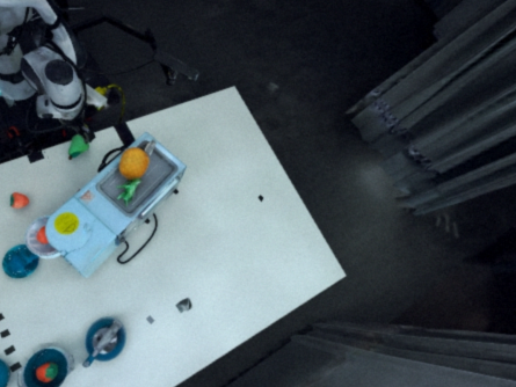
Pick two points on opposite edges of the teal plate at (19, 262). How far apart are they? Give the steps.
Actual span ~ 10.2 cm
Opposite edges: (8, 250), (30, 273)
Span in pixels = sqrt((30 - 8)**2 + (273 - 250)**2) = 32 px
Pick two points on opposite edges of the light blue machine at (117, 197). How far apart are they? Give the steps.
Actual span ~ 44.6 cm
Opposite edges: (61, 255), (166, 148)
Span in pixels = sqrt((166 - 61)**2 + (255 - 148)**2) = 150 px
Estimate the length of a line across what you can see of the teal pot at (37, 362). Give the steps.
Actual span ~ 11.6 cm
Opposite edges: (31, 357), (60, 386)
Span in pixels = sqrt((60 - 31)**2 + (386 - 357)**2) = 41 px
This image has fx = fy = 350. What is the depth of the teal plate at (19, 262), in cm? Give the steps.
Distance from the camera = focal length * actual span / span in pixels = 350 * 10.2 / 32 = 111.6 cm
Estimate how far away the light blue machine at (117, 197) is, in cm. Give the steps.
Distance from the camera = focal length * actual span / span in pixels = 350 * 44.6 / 150 = 104.1 cm
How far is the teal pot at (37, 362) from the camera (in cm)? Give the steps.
Distance from the camera = focal length * actual span / span in pixels = 350 * 11.6 / 41 = 99.0 cm
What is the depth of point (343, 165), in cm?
248.1
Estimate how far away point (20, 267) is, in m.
1.12
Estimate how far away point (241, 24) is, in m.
2.74
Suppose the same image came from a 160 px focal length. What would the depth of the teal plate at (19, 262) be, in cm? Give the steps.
Distance from the camera = focal length * actual span / span in pixels = 160 * 10.2 / 32 = 51.0 cm
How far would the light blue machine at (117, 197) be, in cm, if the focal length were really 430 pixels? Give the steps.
Distance from the camera = focal length * actual span / span in pixels = 430 * 44.6 / 150 = 127.9 cm
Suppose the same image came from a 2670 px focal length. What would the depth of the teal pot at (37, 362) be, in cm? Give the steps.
Distance from the camera = focal length * actual span / span in pixels = 2670 * 11.6 / 41 = 755.4 cm
